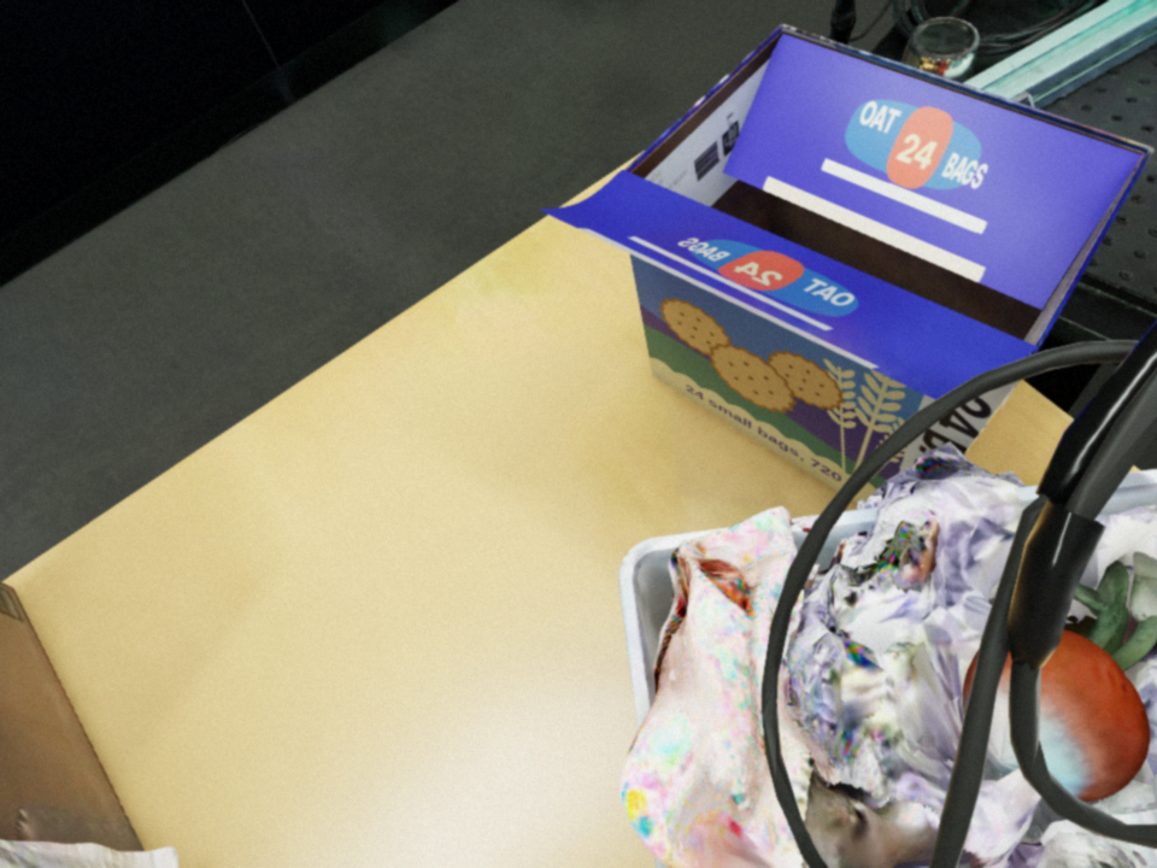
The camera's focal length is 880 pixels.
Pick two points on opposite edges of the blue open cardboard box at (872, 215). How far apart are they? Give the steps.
Real span ≈ 30.6 cm
Opposite edges: (659, 380), (1020, 102)
Apparent span = √((1020 - 659)² + (380 - 102)²) = 456 px
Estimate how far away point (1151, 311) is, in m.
0.69
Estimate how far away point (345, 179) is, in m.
2.01
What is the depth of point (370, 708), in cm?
65.8
